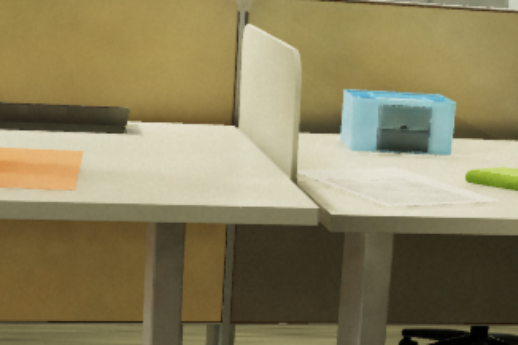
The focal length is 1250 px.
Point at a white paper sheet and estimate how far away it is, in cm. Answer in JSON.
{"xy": [372, 182], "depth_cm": 201.8}
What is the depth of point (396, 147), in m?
2.35
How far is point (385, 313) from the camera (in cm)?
215.8
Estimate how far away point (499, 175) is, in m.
2.06
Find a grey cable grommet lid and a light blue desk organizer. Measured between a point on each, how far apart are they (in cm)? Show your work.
Grey cable grommet lid: at (121, 129), depth ≈ 239.0 cm
Light blue desk organizer: at (374, 112), depth ≈ 233.3 cm
Offset across the image ≈ 48.0 cm
Depth offset = 239.0 − 233.3 = 5.7 cm
Distance = √(offset across the image² + depth offset²) = √(48.0² + 5.7²) = 48.3 cm
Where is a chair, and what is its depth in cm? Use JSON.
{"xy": [479, 341], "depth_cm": 348.0}
